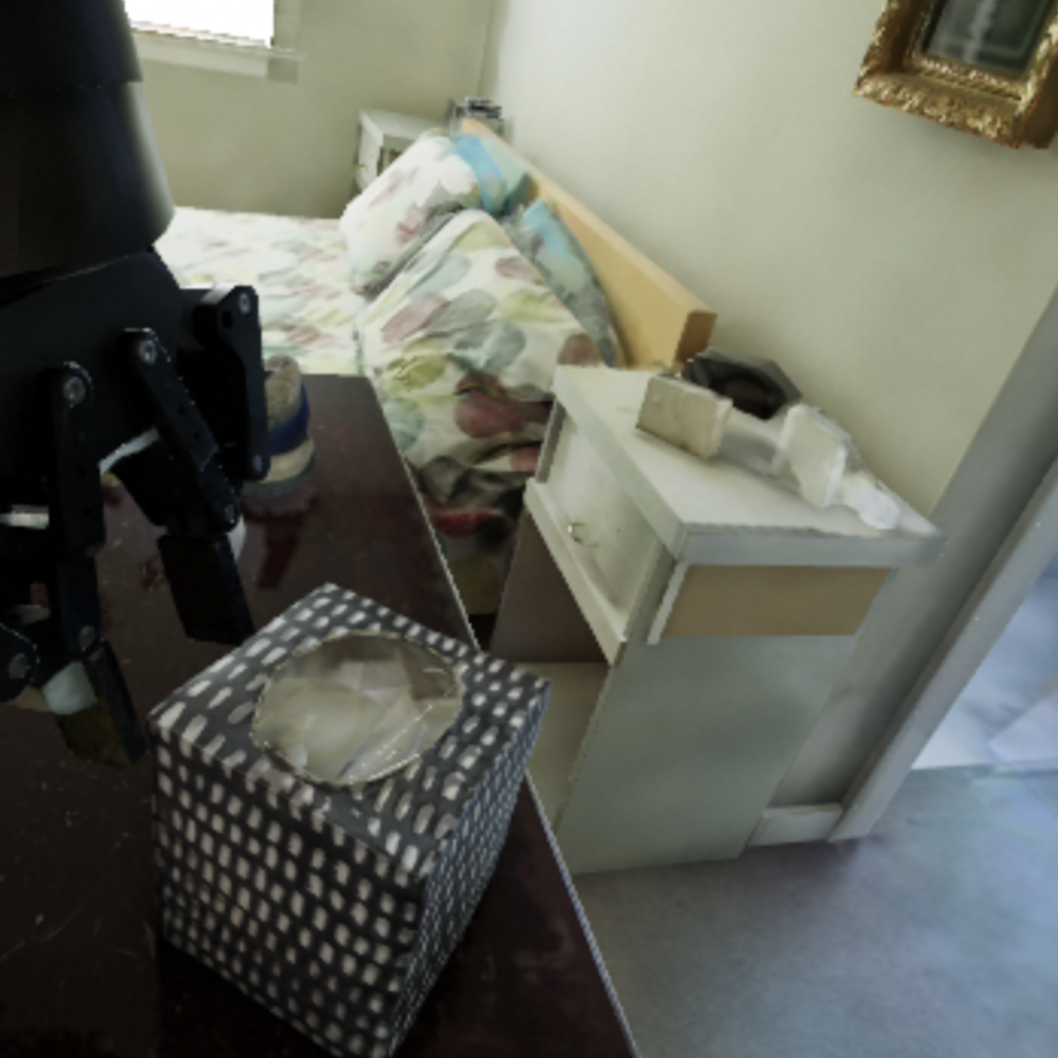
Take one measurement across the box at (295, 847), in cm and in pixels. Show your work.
Real span: about 16.6 cm
Edge pixels: (234, 987), (399, 614)
Apparent span = sqrt((399 - 234)^2 + (987 - 614)^2) = 408 px
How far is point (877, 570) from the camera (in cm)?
108.0
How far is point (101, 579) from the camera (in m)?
0.553
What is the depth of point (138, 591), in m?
0.548
